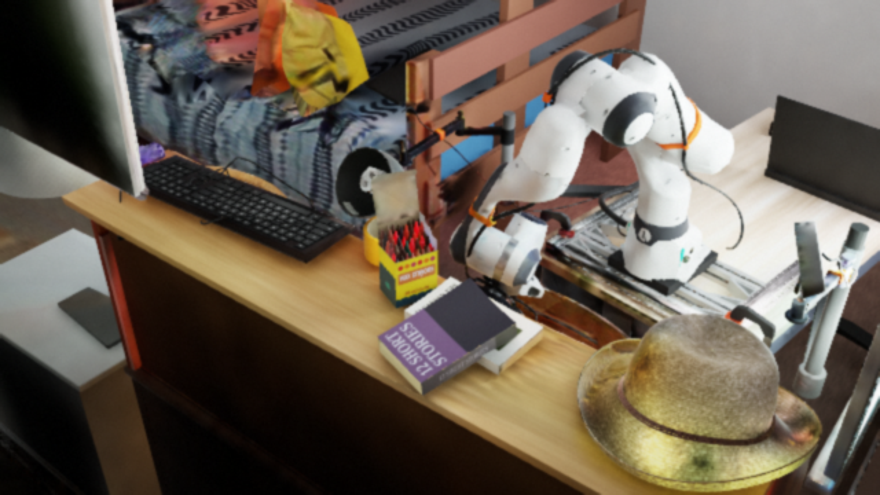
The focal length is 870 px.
[INFO] the hat camera range (m): 1.04
[INFO] distance between the hat @ 686,373 and the book @ 508,354 (m): 0.26
[INFO] the books @ 425,347 distance from lens (m): 1.20
